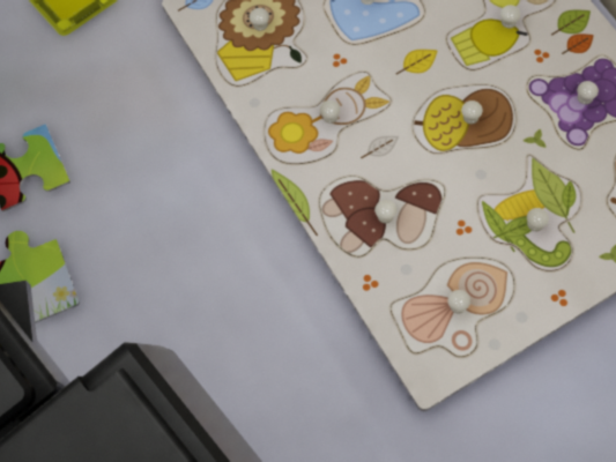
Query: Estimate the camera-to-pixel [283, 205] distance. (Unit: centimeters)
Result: 58.5
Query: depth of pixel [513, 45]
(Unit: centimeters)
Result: 61.0
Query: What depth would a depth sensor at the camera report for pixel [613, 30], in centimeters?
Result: 61.0
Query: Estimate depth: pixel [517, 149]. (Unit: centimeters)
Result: 58.2
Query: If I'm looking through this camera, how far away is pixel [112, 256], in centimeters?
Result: 57.8
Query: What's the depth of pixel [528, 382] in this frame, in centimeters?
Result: 53.6
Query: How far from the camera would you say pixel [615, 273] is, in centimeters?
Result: 55.0
